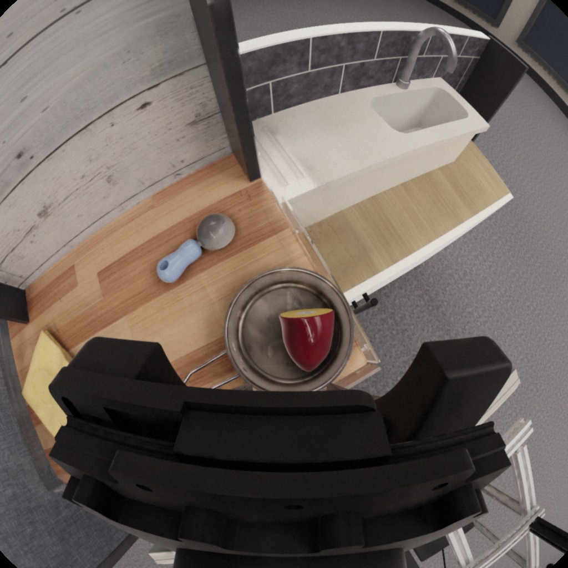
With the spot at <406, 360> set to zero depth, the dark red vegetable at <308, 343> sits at -59.8 centimeters.
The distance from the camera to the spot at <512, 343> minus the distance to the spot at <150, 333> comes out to 54.7 centimeters.
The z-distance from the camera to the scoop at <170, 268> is 21.7 centimeters.
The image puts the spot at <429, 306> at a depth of 81.8 centimeters.
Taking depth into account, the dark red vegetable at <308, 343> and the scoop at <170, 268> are 13.1 centimeters apart.
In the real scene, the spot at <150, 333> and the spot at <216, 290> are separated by 7.6 centimeters, point to point.
